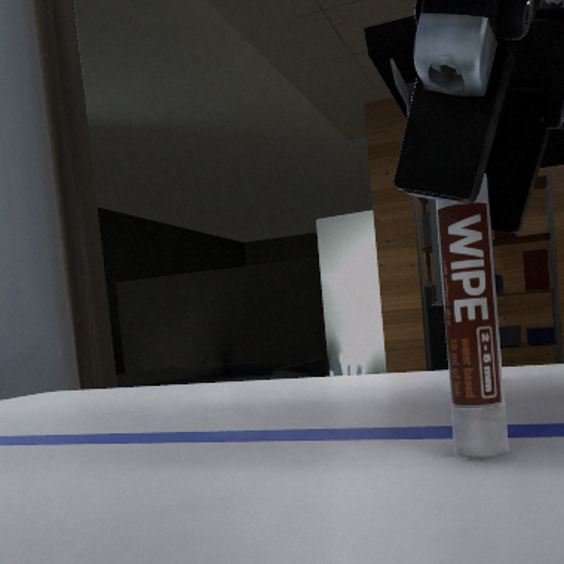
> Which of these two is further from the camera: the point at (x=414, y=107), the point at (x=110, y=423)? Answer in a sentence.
The point at (x=110, y=423) is further away.
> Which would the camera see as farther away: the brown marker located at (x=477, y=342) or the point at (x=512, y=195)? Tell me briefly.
The point at (x=512, y=195), by depth.
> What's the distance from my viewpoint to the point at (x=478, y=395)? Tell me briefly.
Depth: 16.1 centimeters.
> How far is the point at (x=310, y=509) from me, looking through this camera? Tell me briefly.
Roughly 13.4 centimeters.
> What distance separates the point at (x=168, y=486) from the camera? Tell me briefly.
Maybe 17.4 centimeters.
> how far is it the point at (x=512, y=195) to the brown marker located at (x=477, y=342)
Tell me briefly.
roughly 6.0 centimeters
